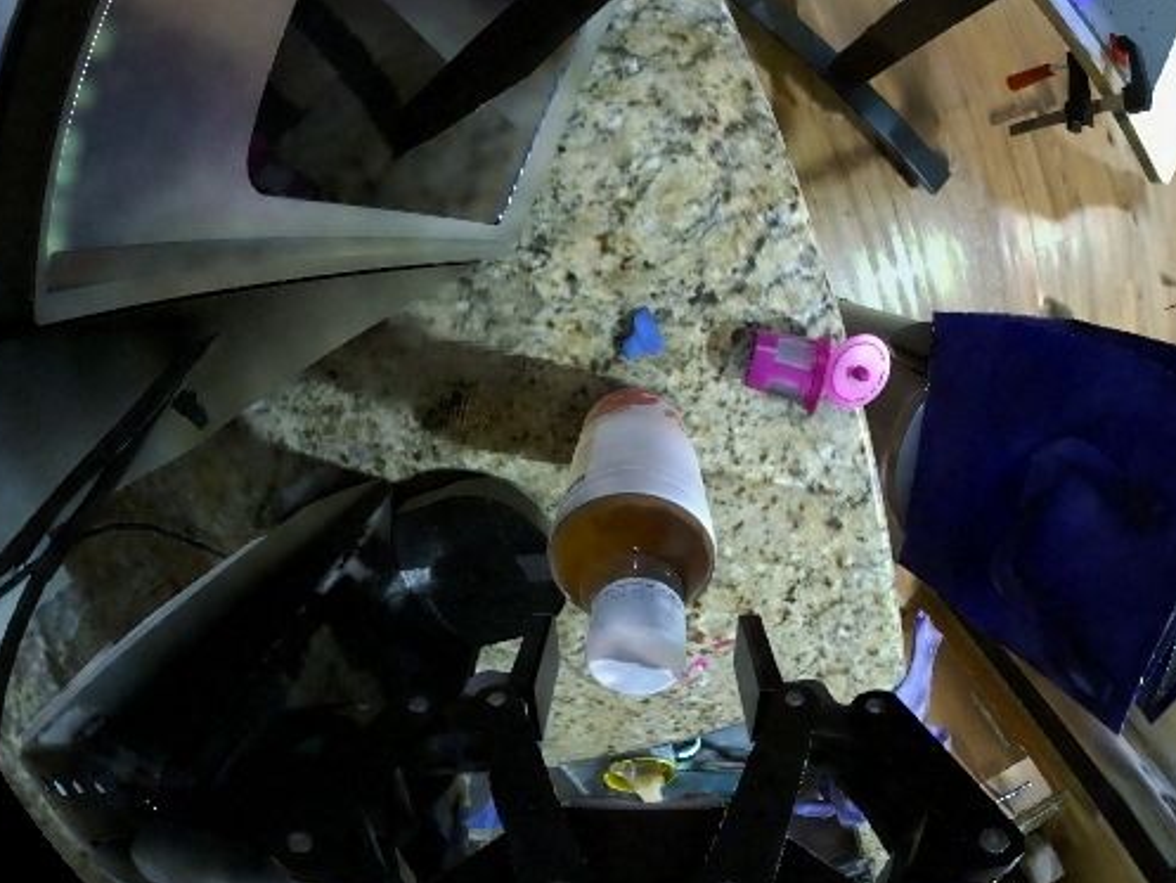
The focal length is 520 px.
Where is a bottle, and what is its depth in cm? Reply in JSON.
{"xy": [611, 538], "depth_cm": 16.9}
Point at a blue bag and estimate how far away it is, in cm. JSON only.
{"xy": [1025, 432], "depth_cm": 38.2}
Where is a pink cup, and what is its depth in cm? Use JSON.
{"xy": [857, 379], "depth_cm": 32.2}
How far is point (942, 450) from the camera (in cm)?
50.9
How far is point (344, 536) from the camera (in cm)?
26.3
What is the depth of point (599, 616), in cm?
14.3
